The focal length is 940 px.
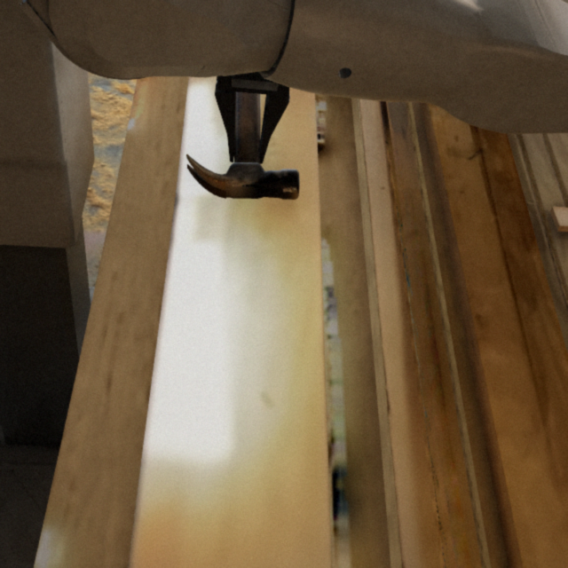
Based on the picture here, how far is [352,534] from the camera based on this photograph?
2.391ft

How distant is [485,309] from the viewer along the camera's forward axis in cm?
81.8

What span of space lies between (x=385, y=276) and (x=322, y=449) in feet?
0.687

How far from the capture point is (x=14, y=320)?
3.691 ft

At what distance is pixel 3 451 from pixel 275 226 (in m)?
0.608

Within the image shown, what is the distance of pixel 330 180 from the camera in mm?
1034

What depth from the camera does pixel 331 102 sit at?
3.742 feet

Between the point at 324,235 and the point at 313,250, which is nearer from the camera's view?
the point at 313,250

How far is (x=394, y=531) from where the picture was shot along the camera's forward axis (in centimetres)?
70.6

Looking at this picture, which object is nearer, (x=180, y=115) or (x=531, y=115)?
(x=531, y=115)

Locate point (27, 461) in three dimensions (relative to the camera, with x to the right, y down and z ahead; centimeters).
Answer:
(-35.1, 24.3, 128.7)

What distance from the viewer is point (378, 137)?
1.034 m

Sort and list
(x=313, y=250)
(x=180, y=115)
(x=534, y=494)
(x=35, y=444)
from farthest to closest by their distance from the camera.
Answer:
(x=35, y=444) > (x=180, y=115) > (x=313, y=250) > (x=534, y=494)

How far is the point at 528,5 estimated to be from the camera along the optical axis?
0.763 m

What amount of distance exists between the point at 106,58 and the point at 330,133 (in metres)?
0.477

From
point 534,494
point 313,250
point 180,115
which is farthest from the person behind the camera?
point 180,115

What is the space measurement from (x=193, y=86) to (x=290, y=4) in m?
0.405

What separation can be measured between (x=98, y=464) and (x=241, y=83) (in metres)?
0.359

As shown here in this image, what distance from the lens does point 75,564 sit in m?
0.693

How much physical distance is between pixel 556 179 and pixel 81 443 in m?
0.569

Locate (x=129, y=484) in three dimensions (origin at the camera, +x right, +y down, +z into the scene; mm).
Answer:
(-123, 158, 745)

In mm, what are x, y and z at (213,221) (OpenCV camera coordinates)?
(-68, -60, 909)

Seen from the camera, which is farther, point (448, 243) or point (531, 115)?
point (448, 243)
